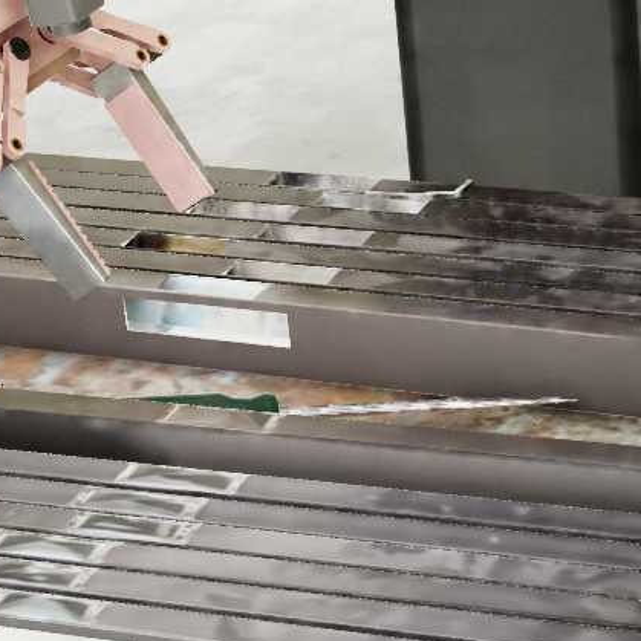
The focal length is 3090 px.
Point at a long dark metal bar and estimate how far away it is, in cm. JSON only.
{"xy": [589, 361], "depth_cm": 128.5}
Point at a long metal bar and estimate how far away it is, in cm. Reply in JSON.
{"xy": [283, 569], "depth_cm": 113.4}
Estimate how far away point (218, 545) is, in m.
1.16
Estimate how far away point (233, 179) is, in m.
1.48
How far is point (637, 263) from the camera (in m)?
1.34
